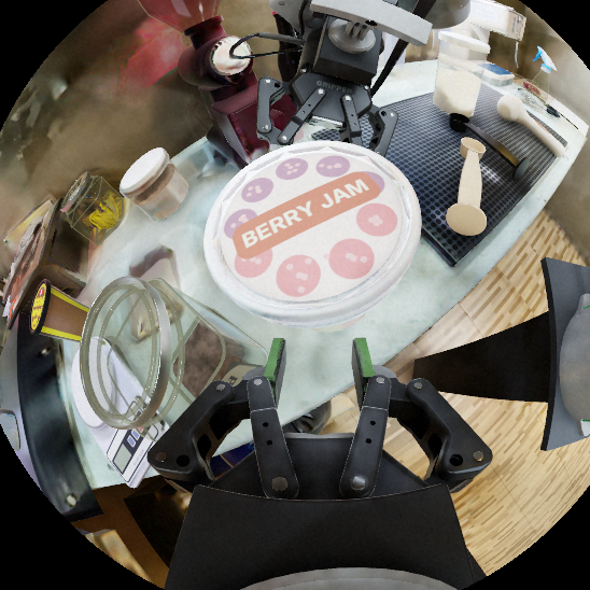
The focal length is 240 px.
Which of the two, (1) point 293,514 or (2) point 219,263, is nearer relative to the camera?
(1) point 293,514

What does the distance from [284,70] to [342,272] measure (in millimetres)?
386

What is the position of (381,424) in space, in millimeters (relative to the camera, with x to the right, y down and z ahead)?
(33, 52, 81)

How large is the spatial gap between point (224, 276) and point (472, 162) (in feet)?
1.065

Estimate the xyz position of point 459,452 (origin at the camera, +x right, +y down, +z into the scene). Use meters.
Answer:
(0.061, 0.062, 0.062)

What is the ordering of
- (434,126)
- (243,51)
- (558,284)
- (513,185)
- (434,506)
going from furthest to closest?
(434,126)
(513,185)
(243,51)
(558,284)
(434,506)

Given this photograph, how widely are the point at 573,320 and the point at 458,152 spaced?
291 mm

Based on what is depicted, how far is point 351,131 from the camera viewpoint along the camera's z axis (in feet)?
0.572

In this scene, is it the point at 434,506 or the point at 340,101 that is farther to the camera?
the point at 340,101

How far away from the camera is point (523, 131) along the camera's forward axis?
237 mm

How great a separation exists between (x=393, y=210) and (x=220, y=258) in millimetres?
103

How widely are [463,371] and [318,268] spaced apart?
59.8 cm

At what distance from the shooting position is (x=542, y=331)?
0.215 meters

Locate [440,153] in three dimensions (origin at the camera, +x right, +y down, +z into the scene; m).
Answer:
(0.212, -0.206, 0.258)

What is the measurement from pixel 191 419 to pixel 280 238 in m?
0.103

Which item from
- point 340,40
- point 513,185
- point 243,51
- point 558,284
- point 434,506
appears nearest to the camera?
point 434,506

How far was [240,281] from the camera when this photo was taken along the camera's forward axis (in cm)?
12.6

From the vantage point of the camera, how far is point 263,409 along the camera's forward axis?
3.72 inches

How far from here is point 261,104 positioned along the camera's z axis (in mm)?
159

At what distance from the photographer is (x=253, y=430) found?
84mm

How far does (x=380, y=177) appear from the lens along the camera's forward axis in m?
0.128

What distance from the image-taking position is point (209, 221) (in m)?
0.141

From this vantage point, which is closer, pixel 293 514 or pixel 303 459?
pixel 293 514
